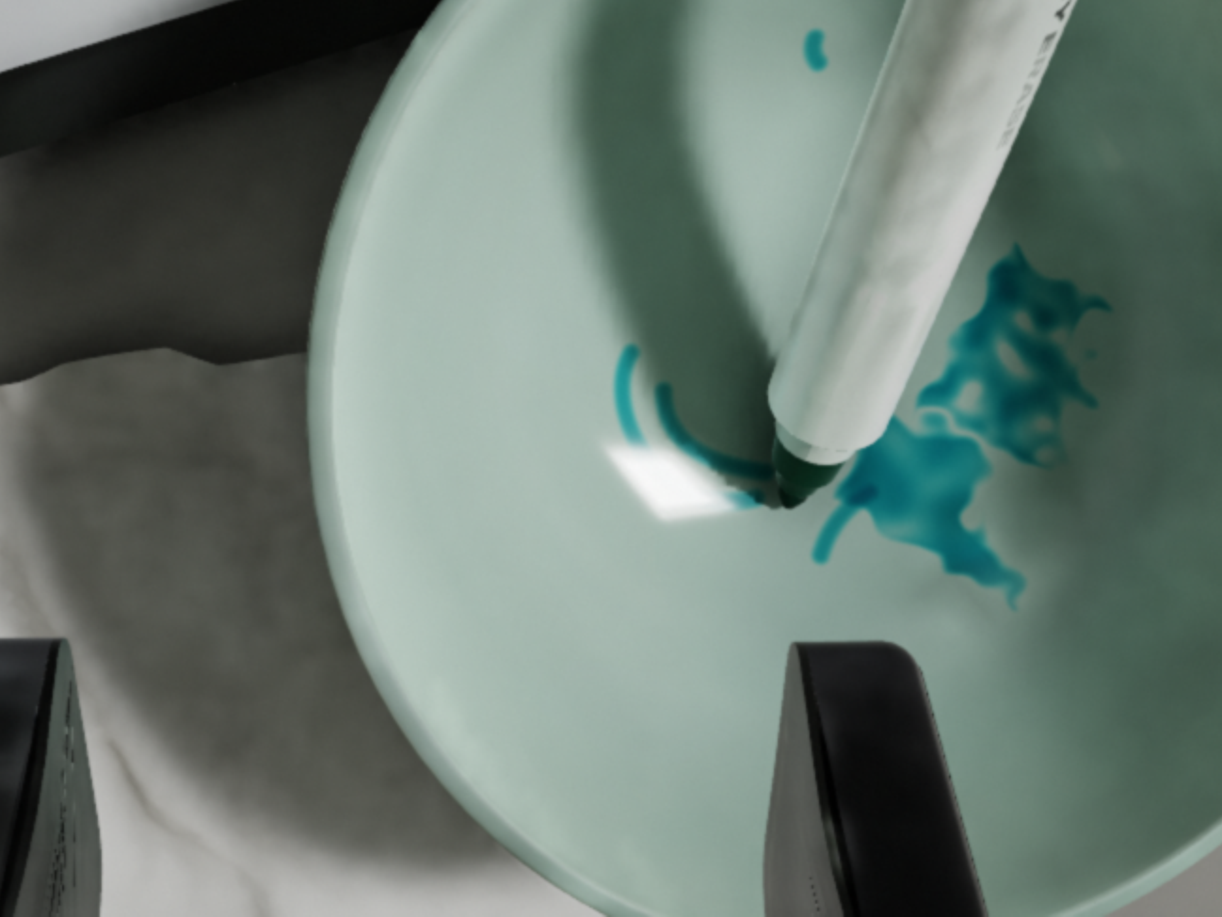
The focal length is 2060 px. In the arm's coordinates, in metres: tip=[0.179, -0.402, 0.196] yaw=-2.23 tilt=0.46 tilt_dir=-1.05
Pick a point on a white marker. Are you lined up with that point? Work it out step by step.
White marker: at (953, 68)
Spot straight below the gripper: (203, 299)
Error right in the image ≈ 0.083 m
Error up in the image ≈ 0.034 m
Image right, in the arm's axes = (cos(yaw), sin(yaw)) = (cos(-2.23), sin(-2.23)) = (-0.612, -0.790)
Image up, in the arm's axes = (-sin(yaw), cos(yaw)) = (0.790, -0.612)
Move = error right × image right + error up × image up = 0.083 × (-0.612, -0.790) + 0.034 × (0.790, -0.612) = (-0.024, -0.086) m
Target = tip + move = (0.179, -0.402) + (-0.024, -0.086) = (0.155, -0.488) m
Distance to move = √((-0.024)² + (-0.086)²) = 0.089 m
Lined up (within 0.02 m)? 0.089 ≥ 0.02, so no
